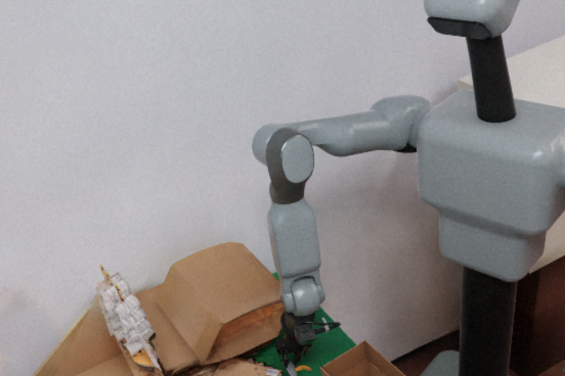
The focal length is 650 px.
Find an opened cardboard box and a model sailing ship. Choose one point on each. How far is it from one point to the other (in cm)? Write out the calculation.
Opened cardboard box: pixel (233, 313), depth ≈ 160.6 cm
Model sailing ship: pixel (113, 290), depth ≈ 144.5 cm
Difference in the image plane ≈ 27.1 cm
Depth difference = 160.6 − 144.5 = 16.1 cm
Distance = √(difference in the image plane² + depth difference²) = √(27.1² + 16.1²) = 31.5 cm
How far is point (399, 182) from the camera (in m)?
2.145
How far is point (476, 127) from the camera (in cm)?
130.1
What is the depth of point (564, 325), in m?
2.371
